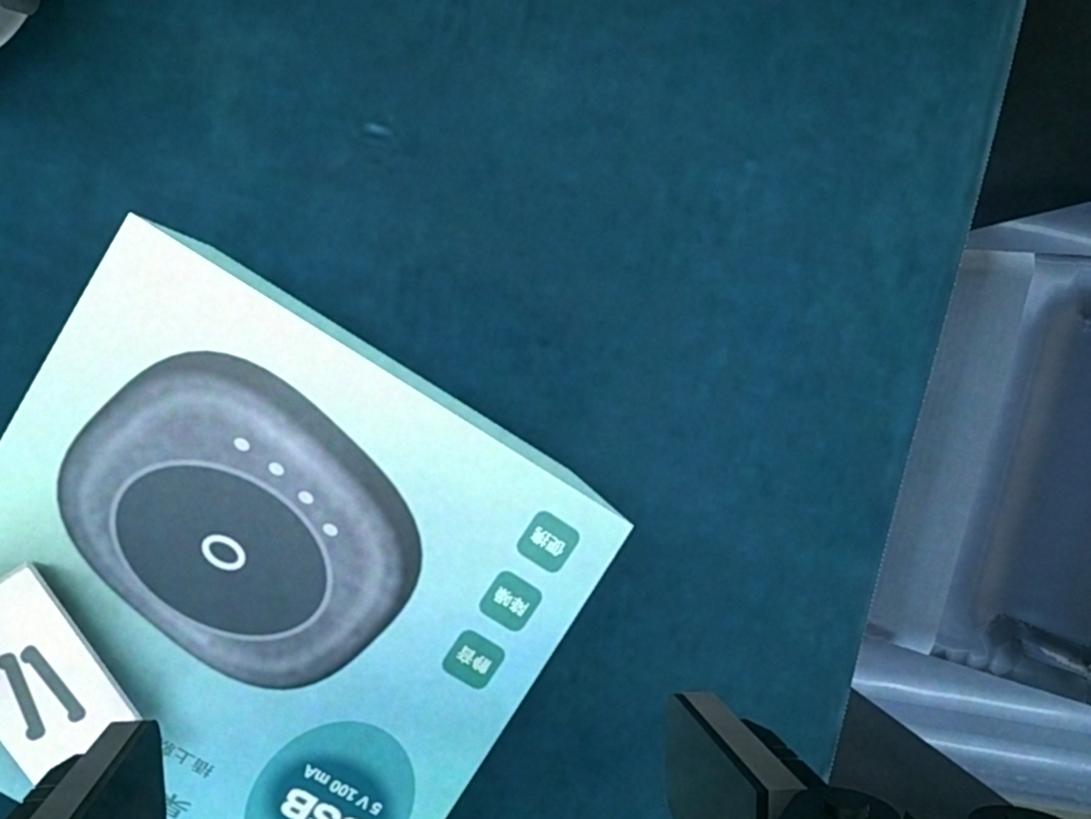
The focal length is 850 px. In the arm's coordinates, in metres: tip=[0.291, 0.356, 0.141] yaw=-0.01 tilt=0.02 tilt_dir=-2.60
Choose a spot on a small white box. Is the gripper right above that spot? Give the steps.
Small white box: at (11, 639)
Spot straight below the gripper: (415, 601)
Error right in the picture ≈ -0.105 m
Error up in the picture ≈ -0.002 m
Picture right, in the arm's axes = (cos(yaw), sin(yaw)) = (cos(-0.01), sin(-0.01)) = (1.000, -0.010)
Picture up, in the arm's axes = (-sin(yaw), cos(yaw)) = (0.010, 1.000)
Move = error right × picture right + error up × picture up = -0.105 × (1.000, -0.010) + (-0.002) × (0.010, 1.000) = (-0.105, -0.001) m
Goal = tip + move = (0.291, 0.356) + (-0.105, -0.001) = (0.186, 0.355) m
Length of the move = √((-0.105)² + (-0.001)²) = 0.105 m
Lined up (within 0.02 m)? 0.105 ≥ 0.02, so no
